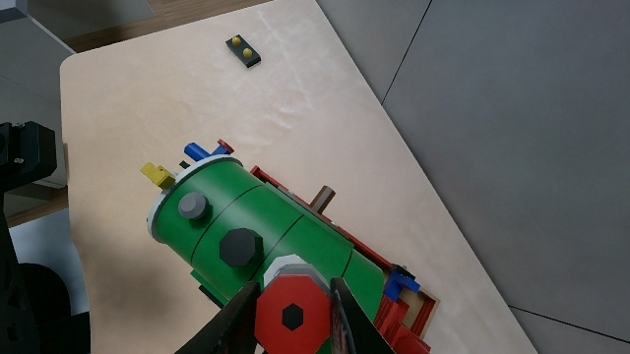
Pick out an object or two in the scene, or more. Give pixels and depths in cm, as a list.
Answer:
- black rectangular block (253, 59): 44.0 cm
- octagonal cylinder (283, 310): 7.8 cm
- blue bar (395, 286): 26.7 cm

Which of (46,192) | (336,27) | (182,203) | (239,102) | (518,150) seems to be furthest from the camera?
(46,192)

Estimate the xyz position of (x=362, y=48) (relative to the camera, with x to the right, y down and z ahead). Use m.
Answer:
(0.099, -0.266, 0.423)

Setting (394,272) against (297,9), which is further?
(297,9)

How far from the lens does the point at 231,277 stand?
6.70 inches

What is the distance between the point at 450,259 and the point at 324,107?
0.348 meters

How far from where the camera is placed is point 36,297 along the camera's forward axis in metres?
0.398

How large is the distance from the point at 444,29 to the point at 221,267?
1.169 ft

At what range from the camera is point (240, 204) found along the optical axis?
188 millimetres

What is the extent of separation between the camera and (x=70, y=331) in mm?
352

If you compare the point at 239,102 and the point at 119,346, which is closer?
the point at 119,346

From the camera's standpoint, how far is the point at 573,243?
20.7cm

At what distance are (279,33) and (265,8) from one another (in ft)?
0.317

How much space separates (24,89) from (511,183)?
1.305 meters

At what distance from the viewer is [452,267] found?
1.057 ft

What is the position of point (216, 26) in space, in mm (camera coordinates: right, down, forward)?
(-237, -362, 489)

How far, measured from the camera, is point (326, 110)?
415mm

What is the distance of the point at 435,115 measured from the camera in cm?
31.0
